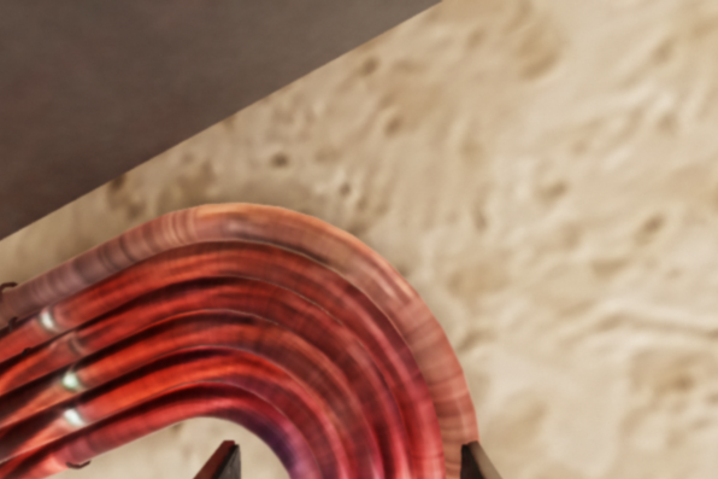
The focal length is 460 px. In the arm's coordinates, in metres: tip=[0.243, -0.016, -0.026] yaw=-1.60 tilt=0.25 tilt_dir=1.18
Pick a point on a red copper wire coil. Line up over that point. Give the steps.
Red copper wire coil: at (349, 439)
Spot straight below the gripper: (355, 467)
Offset right in the image ≈ -0.002 m
Offset up in the image ≈ 0.010 m
Image right, in the arm's axes = (cos(yaw), sin(yaw)) = (cos(-1.60), sin(-1.60)) = (-0.029, -1.000)
Image up, in the arm's axes = (-sin(yaw), cos(yaw)) = (1.000, -0.029)
Move = offset right * image right + offset up * image up = -0.002 * (-0.029, -1.000) + 0.010 * (1.000, -0.029) = (0.010, 0.002) m
New position = tip + move = (0.243, -0.016) + (0.010, 0.002) = (0.253, -0.014) m
Distance to move = sqrt(0.010^2 + 0.002^2) = 0.010 m
Lined up before moving (within 0.02 m)? 0.010 < 0.02, so yes
